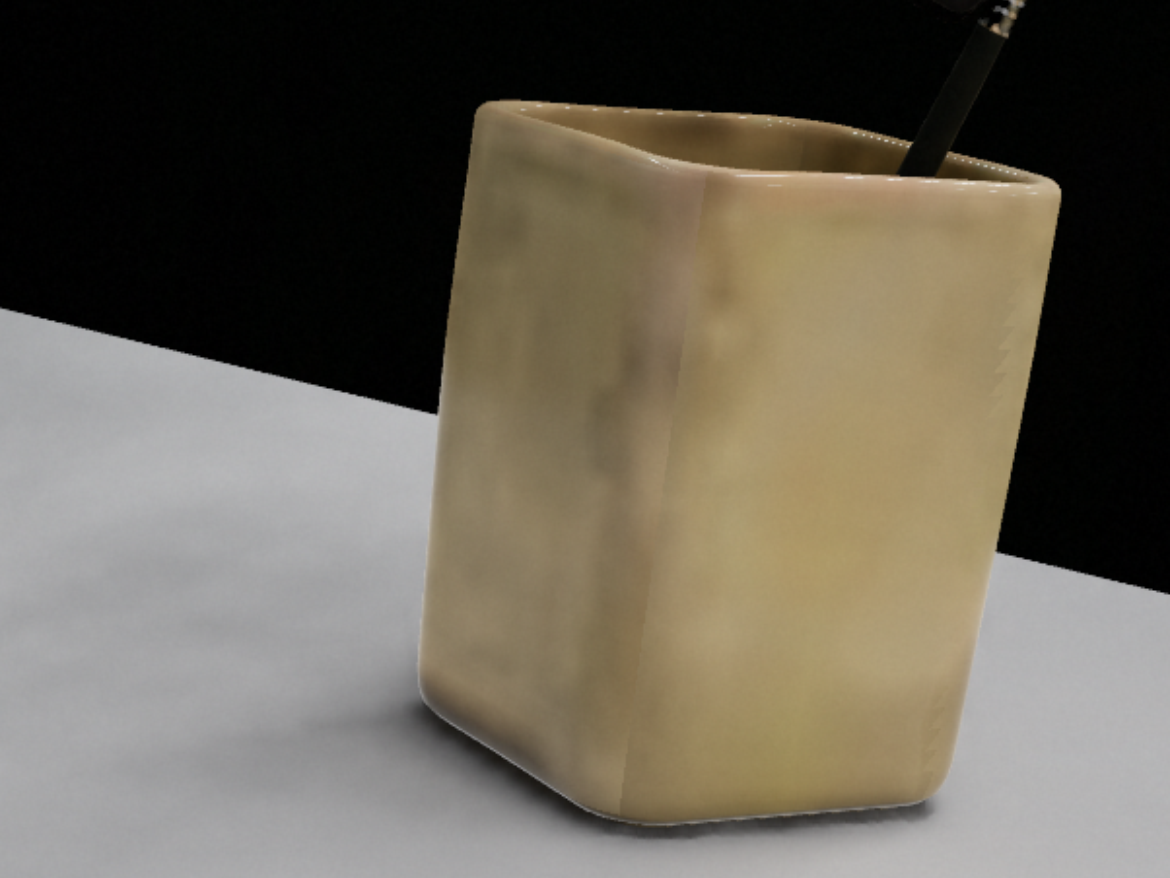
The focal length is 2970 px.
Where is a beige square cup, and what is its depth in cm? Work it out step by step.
Location: (780, 494)
Endpoints: (437, 434), (1002, 510)
Apparent size = √((1002 - 437)² + (510 - 434)²) = 570 px
Real size ≈ 9.7 cm
Distance = focal length · real size / apparent size = 2970 · 9.7 / 570 = 50.5 cm
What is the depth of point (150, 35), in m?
2.028
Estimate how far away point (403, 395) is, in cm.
195.4
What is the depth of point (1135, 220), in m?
1.675
